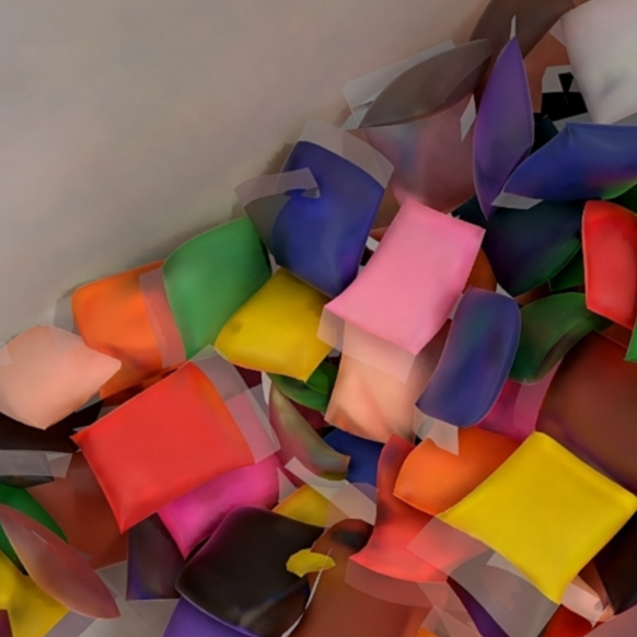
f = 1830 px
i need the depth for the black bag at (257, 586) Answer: 69.6cm.
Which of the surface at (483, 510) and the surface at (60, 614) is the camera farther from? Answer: The surface at (60, 614).
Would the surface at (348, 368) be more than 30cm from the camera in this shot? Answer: Yes.
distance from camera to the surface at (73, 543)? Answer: 77.7cm.
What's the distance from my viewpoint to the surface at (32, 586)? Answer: 75.9cm.
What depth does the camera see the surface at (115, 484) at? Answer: 73.0cm.
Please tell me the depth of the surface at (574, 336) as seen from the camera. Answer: 67.3cm.
